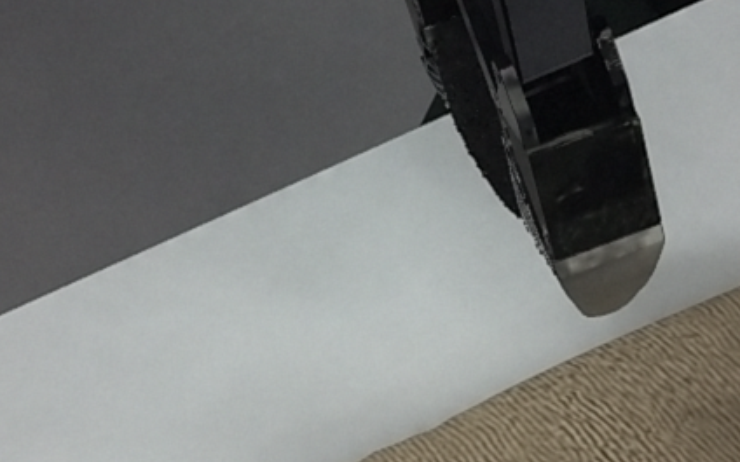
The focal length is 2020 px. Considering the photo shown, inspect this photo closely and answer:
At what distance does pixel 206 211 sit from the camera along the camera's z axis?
5.799 ft

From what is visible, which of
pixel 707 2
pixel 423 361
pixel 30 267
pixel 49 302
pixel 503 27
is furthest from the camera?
pixel 30 267

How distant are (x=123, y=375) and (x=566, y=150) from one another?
19.5 centimetres

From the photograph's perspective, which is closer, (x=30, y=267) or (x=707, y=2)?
(x=707, y=2)

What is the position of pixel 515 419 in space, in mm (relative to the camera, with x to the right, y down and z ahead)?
(39, 50, 537)

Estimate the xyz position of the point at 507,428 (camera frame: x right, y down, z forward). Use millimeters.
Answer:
(36, 52, 535)

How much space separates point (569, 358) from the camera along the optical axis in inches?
22.51

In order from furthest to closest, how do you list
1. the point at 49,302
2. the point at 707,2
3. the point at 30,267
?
the point at 30,267 > the point at 707,2 > the point at 49,302

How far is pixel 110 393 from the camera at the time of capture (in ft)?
1.932

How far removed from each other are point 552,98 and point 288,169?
134.4 centimetres

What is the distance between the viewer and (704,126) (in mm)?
631

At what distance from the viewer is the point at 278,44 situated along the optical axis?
6.282 feet

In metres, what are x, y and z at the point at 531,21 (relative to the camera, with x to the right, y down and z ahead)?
(0.035, -0.045, 0.435)

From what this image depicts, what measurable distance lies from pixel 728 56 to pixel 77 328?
0.226 m

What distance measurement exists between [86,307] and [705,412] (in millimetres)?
196

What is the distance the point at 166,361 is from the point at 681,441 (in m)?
0.159

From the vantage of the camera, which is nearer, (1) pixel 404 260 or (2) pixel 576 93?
(2) pixel 576 93

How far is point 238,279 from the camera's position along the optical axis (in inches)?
24.17

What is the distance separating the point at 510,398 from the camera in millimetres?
544

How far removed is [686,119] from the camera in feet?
2.081

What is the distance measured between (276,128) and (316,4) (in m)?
0.175

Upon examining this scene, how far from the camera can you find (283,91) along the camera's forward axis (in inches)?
73.46
